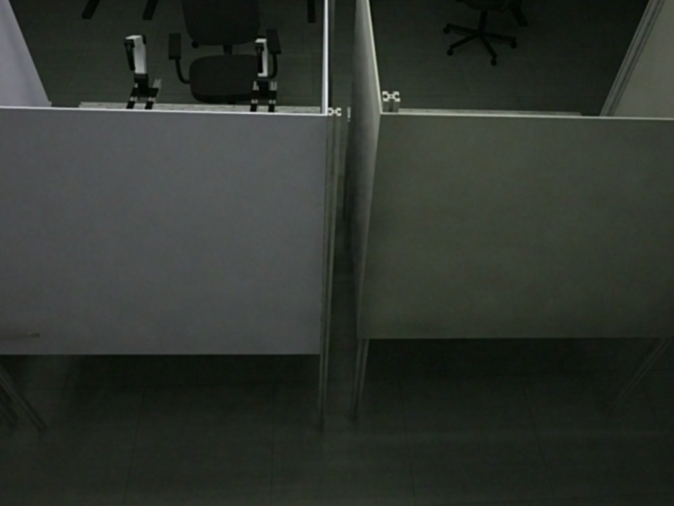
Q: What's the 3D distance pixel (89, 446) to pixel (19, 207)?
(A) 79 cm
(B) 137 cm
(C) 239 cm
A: (B)
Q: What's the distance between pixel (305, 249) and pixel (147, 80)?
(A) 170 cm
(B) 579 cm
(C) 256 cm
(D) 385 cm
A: (A)
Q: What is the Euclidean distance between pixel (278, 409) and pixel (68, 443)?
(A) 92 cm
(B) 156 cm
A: (A)
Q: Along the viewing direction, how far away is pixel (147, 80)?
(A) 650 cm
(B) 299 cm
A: (B)
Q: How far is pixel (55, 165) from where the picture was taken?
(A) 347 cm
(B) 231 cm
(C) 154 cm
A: (C)
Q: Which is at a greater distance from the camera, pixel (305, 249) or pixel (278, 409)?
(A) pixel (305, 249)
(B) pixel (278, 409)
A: (B)
